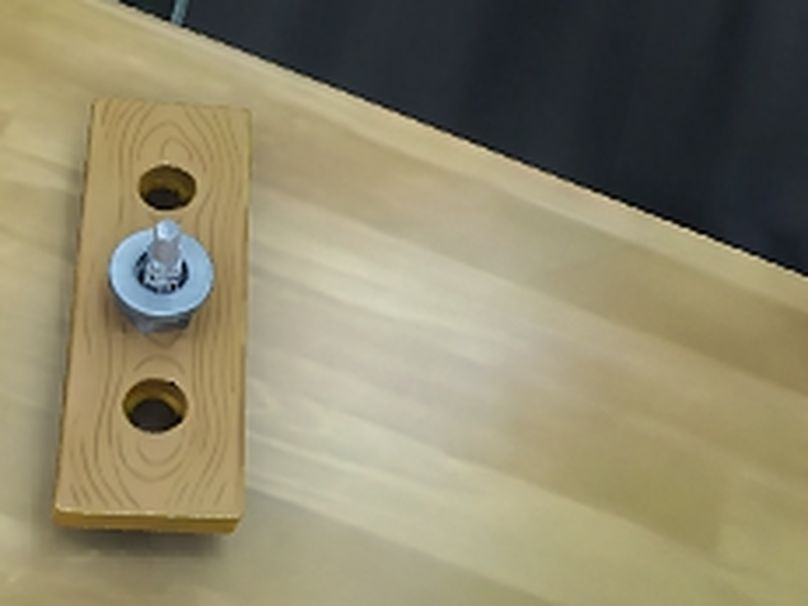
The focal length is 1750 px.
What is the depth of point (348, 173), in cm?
47.0
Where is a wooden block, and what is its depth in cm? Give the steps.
Position in the image: (134, 141)
Edges: (70, 311), (247, 320)
Size in pixels = √((247 - 70)² + (320 - 311)²) = 177 px
Physical size ≈ 4.1 cm
Distance = focal length · physical size / size in pixels = 1750 · 4.1 / 177 = 40.5 cm
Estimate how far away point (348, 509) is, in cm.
41.5
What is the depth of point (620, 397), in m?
0.452
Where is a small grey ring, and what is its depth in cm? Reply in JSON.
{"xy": [134, 303], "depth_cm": 39.4}
